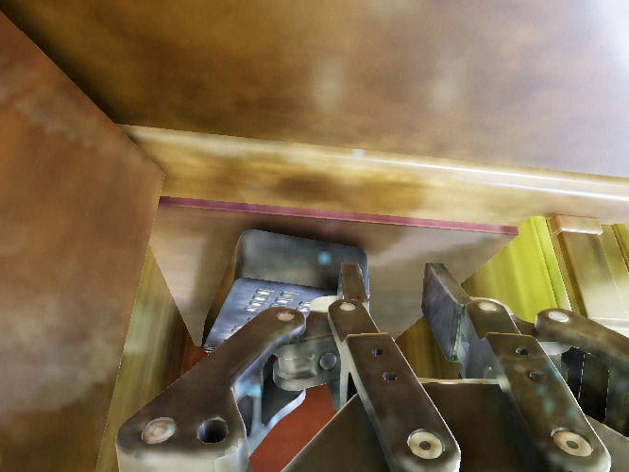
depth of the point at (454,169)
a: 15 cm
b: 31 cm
a: 15 cm
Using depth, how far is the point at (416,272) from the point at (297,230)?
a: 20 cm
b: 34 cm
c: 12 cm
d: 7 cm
d: 7 cm
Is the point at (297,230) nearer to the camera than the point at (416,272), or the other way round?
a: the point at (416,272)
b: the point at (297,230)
b: the point at (297,230)
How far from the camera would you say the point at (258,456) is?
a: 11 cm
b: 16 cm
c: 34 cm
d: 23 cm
c: 34 cm
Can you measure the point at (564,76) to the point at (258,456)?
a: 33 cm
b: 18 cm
a: 33 cm
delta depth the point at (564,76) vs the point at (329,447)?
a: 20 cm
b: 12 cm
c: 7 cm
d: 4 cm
d: 4 cm
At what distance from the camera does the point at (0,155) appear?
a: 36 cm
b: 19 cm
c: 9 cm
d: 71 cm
c: 9 cm
